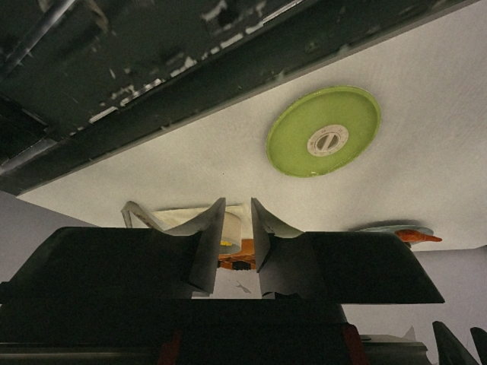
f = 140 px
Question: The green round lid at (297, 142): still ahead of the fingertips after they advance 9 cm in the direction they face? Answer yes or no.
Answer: No.

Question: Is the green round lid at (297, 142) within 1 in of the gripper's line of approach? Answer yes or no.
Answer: No.

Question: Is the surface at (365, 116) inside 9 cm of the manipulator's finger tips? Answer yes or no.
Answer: No.

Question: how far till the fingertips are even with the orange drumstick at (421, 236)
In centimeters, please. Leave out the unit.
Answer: 2.9

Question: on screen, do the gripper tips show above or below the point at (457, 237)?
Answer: Above.

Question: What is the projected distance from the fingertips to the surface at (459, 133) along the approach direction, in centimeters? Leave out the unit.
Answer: 6.9

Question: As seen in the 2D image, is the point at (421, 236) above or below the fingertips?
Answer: Below.

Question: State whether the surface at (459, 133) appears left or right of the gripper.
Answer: right

